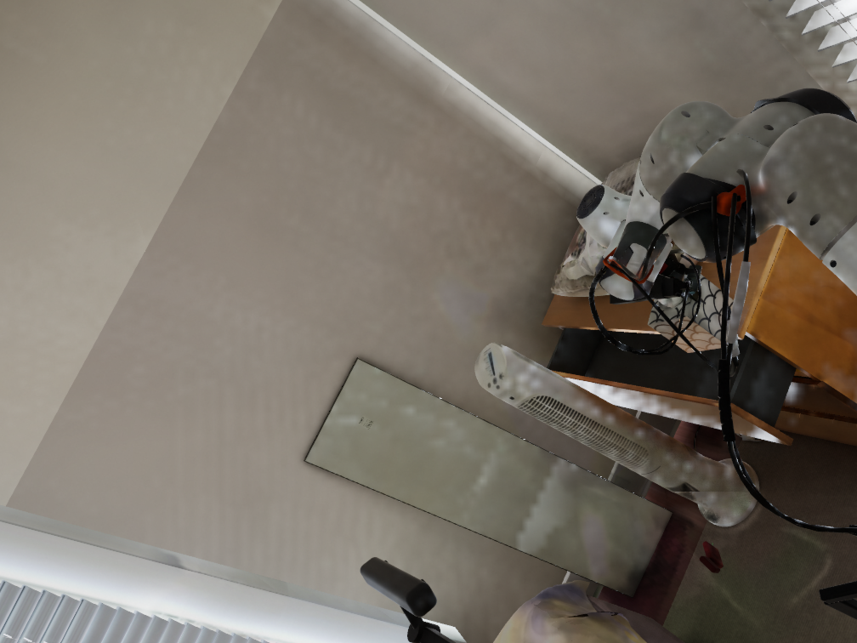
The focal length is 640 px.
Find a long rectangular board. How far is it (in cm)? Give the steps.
Position in the image: (601, 533)
Edge pixels: (467, 529), (514, 434)
Size in pixels = √((514 - 467)² + (529 - 434)²) = 106 px
Actual size ≈ 34.3 cm
Distance = focal length · actual size / size in pixels = 640 · 34.3 / 106 = 207.1 cm
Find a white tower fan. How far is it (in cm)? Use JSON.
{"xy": [677, 473], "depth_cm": 200.5}
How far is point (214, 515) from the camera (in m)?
1.81
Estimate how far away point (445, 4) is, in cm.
162.1
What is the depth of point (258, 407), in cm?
182.6
